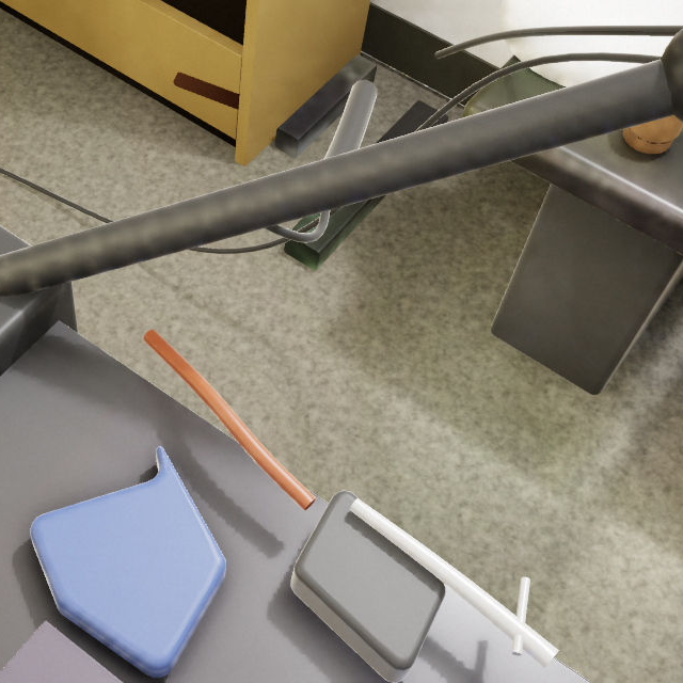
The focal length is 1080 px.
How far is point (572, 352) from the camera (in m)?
1.508
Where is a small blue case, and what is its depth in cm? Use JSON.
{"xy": [116, 559], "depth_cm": 59.8}
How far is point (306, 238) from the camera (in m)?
0.910
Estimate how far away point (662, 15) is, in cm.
123.6
